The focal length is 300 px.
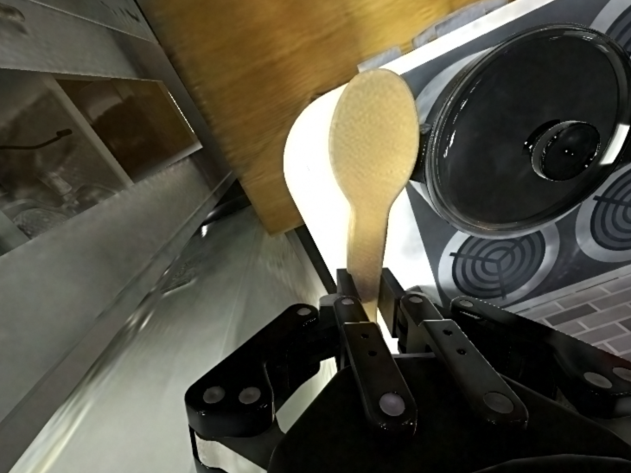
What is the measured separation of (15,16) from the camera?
387 mm

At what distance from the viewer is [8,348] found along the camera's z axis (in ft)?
0.874

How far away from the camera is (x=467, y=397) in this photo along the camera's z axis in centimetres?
7.3

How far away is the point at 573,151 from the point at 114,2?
1017 mm

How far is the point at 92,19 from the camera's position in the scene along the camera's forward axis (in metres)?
0.612

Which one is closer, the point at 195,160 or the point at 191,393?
the point at 191,393

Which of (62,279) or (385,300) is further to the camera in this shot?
(62,279)

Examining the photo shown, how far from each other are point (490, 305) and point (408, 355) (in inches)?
1.87

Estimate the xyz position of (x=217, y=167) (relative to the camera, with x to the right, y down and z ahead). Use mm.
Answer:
(-309, -218, 930)

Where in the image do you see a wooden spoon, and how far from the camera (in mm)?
(383, 159), 133 mm

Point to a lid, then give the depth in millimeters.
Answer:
(525, 92), 153 millimeters

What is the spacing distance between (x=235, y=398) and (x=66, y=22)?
2.488 ft

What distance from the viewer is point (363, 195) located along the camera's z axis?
139mm

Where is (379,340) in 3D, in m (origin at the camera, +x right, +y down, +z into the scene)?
(0.020, 0.032, 0.093)

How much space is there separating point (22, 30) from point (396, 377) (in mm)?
662

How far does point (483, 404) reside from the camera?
2.74 inches

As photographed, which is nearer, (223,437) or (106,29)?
(223,437)

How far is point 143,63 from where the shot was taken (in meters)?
0.743

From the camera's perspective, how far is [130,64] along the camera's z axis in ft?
2.245
